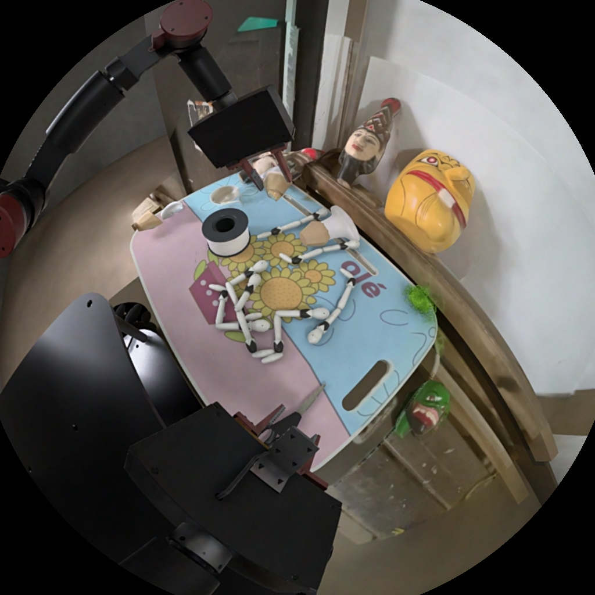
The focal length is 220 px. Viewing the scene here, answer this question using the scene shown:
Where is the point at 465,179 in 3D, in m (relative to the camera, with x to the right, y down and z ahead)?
(0.249, -0.175, 0.228)

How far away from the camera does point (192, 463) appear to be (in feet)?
0.314

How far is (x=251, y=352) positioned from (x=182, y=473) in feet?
0.715

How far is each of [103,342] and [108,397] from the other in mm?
72

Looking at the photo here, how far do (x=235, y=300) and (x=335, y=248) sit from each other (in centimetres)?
20.1

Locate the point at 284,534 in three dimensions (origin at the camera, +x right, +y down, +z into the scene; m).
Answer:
(-0.008, 0.145, 0.079)

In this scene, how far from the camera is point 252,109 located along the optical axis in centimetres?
21.6

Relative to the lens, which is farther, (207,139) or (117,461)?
(207,139)

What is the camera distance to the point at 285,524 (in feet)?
0.284

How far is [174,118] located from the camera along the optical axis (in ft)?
1.819

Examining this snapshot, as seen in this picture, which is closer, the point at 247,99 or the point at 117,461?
the point at 117,461

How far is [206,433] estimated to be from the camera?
0.124 metres

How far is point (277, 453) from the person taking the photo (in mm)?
133

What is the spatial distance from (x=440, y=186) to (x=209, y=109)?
2.261 feet

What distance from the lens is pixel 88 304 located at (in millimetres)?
228

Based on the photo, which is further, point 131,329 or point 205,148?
point 131,329

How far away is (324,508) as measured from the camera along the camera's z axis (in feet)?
0.367
